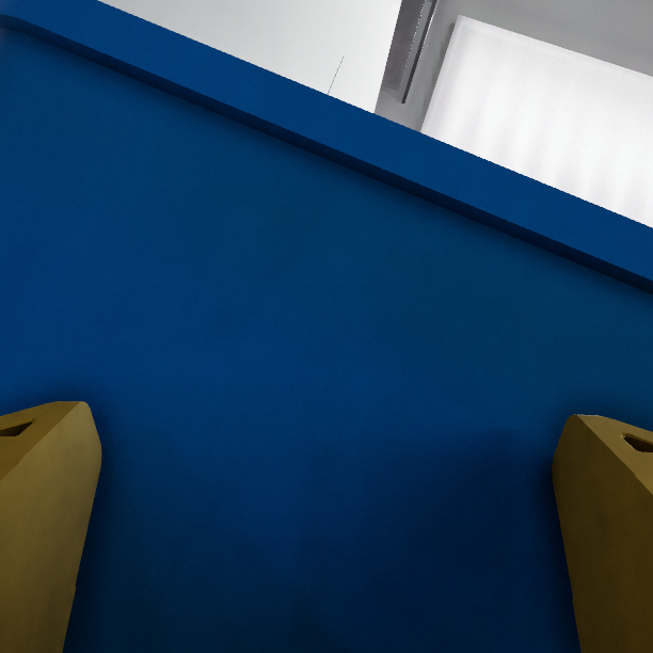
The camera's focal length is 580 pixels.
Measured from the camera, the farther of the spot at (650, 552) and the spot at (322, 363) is the spot at (322, 363).
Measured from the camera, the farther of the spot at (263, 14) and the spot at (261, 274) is the spot at (263, 14).
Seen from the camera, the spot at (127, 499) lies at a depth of 4 inches.
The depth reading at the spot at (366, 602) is 4 inches.
